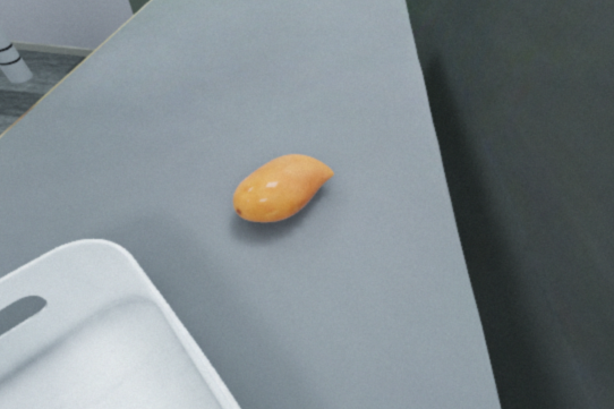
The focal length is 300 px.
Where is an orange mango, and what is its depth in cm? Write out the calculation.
Location: (271, 195)
Edges: (260, 167), (301, 208)
Size in pixels = √((301 - 260)² + (208 - 167)²) = 58 px
True size ≈ 6.2 cm
Distance from the camera = focal length × true size / size in pixels = 300 × 6.2 / 58 = 32.1 cm
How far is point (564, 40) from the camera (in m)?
0.47
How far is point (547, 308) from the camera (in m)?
0.45
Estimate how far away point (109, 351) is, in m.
0.25
